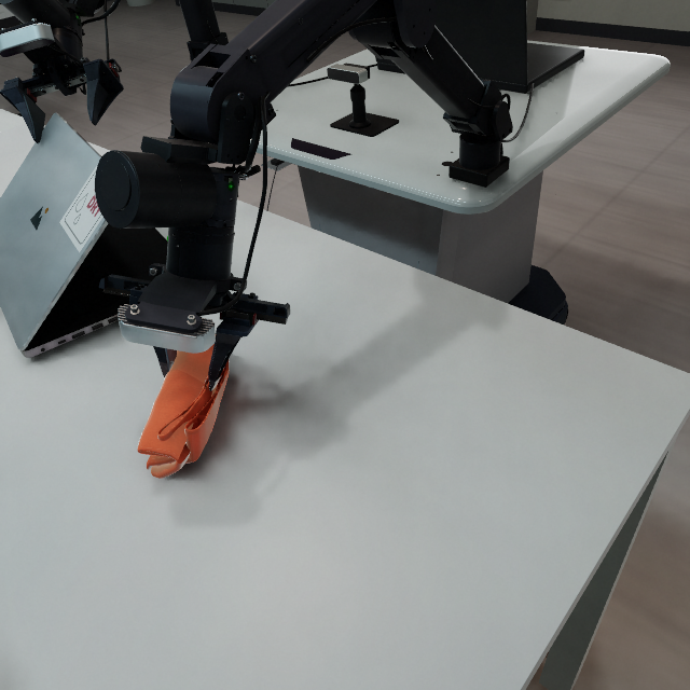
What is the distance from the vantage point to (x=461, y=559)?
18.44 inches

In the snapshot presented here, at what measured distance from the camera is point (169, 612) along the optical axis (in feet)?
1.50

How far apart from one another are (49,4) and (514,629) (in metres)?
0.96

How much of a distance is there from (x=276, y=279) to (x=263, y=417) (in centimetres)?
24.2

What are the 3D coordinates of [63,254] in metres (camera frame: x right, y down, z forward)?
(-0.324, -0.104, 0.695)

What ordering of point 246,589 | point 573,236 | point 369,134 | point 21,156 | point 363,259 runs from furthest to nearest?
1. point 573,236
2. point 21,156
3. point 369,134
4. point 363,259
5. point 246,589

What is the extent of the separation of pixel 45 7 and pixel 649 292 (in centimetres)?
174.9

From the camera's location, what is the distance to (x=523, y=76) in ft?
3.84

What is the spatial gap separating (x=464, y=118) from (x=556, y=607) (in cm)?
63.3

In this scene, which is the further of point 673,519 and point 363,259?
point 673,519

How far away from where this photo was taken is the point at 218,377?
590 mm

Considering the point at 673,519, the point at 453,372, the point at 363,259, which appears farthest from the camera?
the point at 673,519

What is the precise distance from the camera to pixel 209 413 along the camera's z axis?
564 mm

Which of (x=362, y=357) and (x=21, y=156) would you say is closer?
(x=362, y=357)

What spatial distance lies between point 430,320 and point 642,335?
1.29m

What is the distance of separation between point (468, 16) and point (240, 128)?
86.3 cm

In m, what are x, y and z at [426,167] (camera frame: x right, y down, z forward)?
(0.133, -0.290, 0.987)

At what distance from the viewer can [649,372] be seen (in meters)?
0.60

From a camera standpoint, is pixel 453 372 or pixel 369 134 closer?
pixel 453 372

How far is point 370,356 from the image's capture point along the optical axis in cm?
65.6

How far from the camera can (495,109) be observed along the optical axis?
2.708 feet

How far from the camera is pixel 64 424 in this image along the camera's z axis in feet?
2.02

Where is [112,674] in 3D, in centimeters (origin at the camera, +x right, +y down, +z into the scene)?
(-16.3, 23.2, 42.5)
